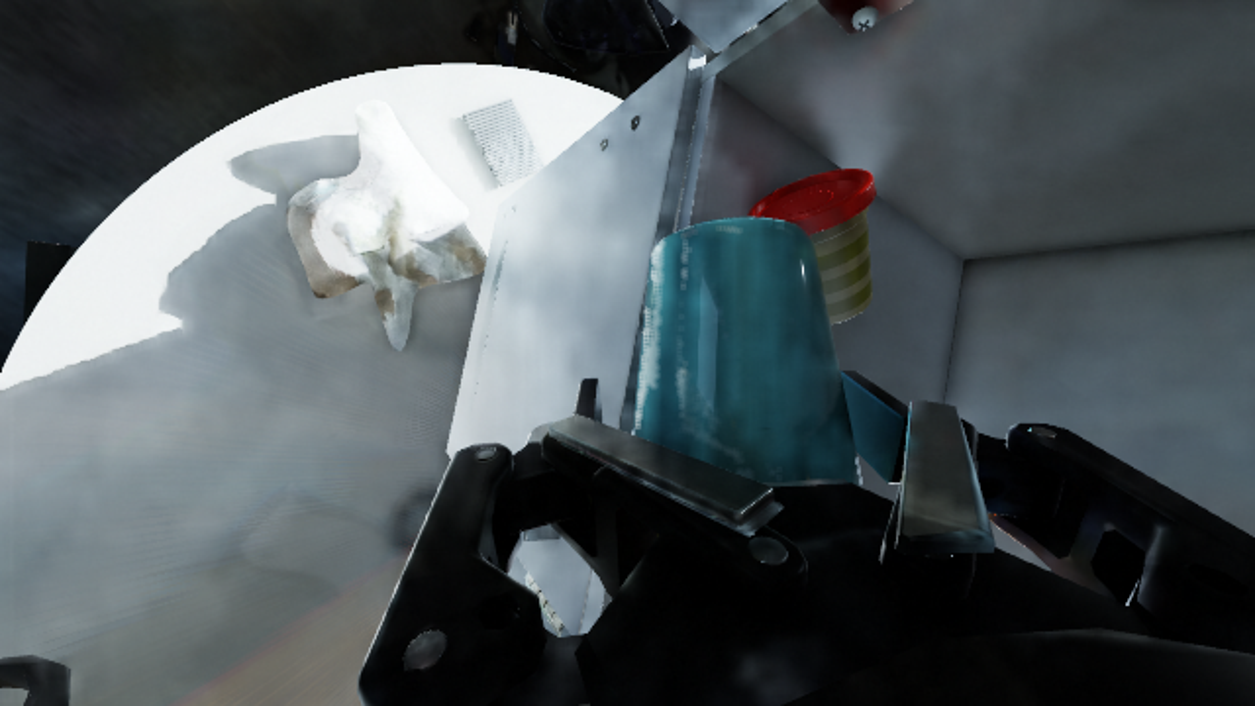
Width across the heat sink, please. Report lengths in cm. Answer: 6.2
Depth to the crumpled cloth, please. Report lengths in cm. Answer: 39.1
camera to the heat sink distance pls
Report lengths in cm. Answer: 49.0
